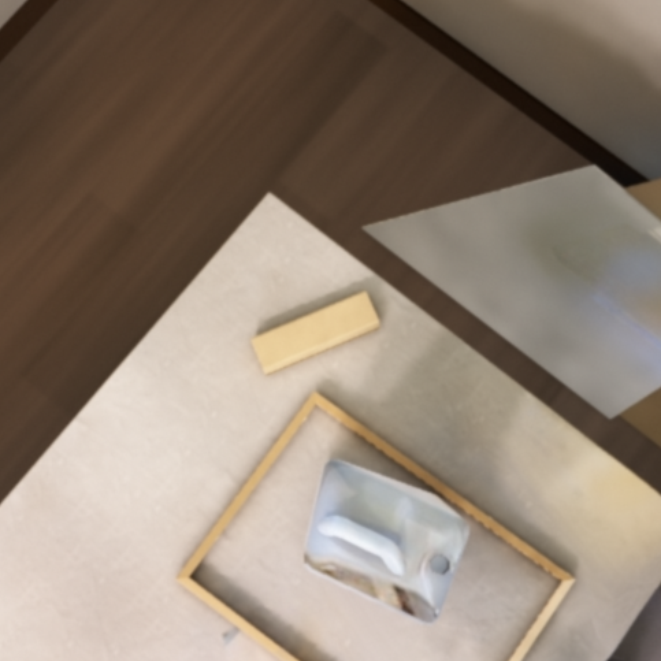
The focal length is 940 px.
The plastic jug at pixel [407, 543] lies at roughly 1.06 m from the camera.
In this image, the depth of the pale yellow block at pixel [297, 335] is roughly 1.31 m.
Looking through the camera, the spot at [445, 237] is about 2.09 m away.
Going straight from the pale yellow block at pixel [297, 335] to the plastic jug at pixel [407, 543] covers 0.36 m.
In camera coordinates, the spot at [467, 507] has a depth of 1.26 m.
